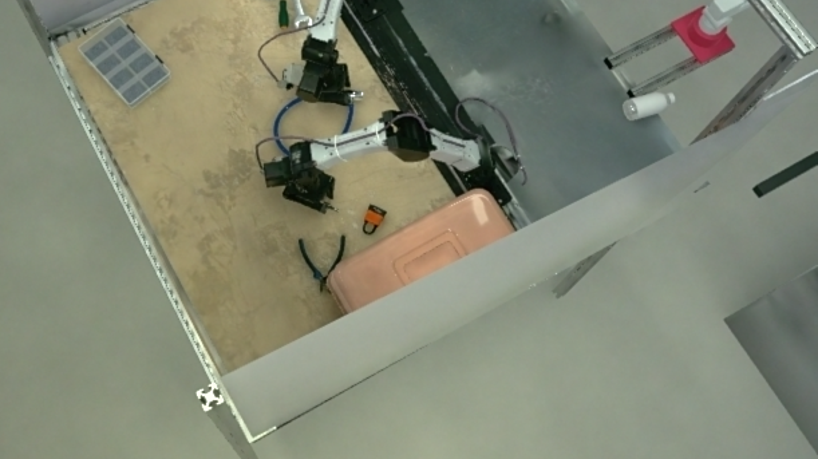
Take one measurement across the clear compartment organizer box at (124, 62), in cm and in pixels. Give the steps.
Real size ≈ 13.9 cm
Edges: (105, 80), (144, 44)
Apparent size = √((144 - 105)² + (80 - 44)²) = 53 px
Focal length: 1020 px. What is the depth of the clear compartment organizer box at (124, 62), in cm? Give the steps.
Distance from the camera = focal length · real size / apparent size = 1020 · 13.9 / 53 = 267.5 cm
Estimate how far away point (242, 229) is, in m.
2.515
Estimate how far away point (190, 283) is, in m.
2.464
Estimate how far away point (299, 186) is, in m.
2.404
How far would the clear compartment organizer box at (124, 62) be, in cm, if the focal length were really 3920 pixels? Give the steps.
Distance from the camera = focal length · real size / apparent size = 3920 · 13.9 / 53 = 1028.1 cm
